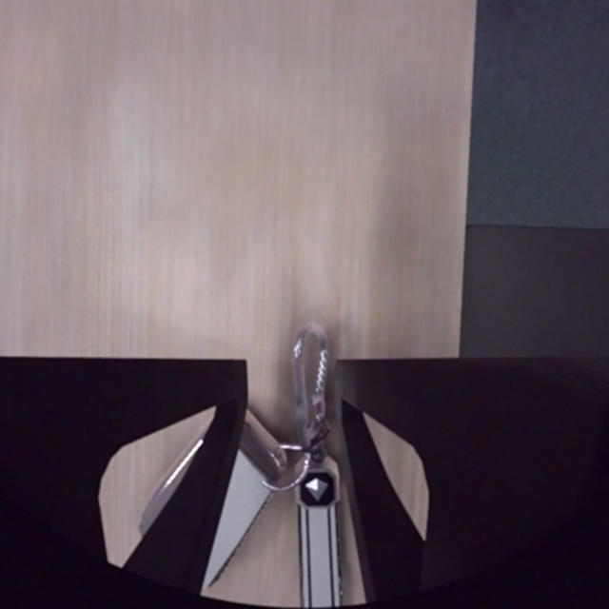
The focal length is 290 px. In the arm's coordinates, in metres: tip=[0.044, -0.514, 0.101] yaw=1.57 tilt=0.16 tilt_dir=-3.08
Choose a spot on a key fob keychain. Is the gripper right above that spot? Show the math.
Key fob keychain: pixel (318, 493)
Where the gripper would land: (293, 367)
Offset right in the image ≈ 0.009 m
Offset up in the image ≈ -0.052 m
Image right, in the arm's axes = (cos(yaw), sin(yaw)) = (cos(1.57), sin(1.57)) = (0.001, 1.000)
Image up, in the arm's axes = (-sin(yaw), cos(yaw)) = (-1.000, 0.001)
Move = offset right × image right + offset up × image up = 0.009 × (0.001, 1.000) + (-0.052) × (-1.000, 0.001) = (0.052, 0.009) m
New position = tip + move = (0.044, -0.514) + (0.052, 0.009) = (0.096, -0.505) m
Distance to move = √(0.052² + 0.009²) = 0.053 m
Lined up (within 0.02 m)? 0.053 ≥ 0.02, so no
